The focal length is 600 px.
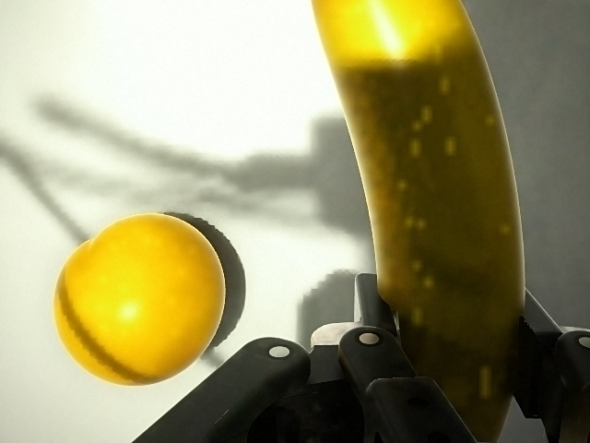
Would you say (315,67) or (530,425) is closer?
(315,67)

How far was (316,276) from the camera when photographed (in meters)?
0.242

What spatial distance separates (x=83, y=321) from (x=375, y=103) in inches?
4.81

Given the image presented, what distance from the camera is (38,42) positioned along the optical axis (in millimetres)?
220

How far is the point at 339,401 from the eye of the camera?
0.392 ft

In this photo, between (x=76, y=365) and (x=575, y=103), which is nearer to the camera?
(x=575, y=103)

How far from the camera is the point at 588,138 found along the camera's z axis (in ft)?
0.737

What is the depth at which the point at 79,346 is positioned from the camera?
0.197m

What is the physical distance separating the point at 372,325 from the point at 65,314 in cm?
11.3

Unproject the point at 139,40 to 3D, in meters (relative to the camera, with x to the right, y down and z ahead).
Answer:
(-0.057, -0.066, 0.219)

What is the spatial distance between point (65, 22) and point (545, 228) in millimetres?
196

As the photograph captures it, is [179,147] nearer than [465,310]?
No

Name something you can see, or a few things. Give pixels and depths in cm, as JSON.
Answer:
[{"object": "yellow round fruit", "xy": [147, 321], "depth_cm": 19.0}]

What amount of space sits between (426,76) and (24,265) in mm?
190

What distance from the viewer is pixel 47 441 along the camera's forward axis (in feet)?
0.877

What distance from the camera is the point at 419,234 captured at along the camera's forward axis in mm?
131

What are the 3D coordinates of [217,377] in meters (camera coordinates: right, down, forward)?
(-0.014, 0.028, 0.108)

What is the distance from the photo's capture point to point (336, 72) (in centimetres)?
13.2
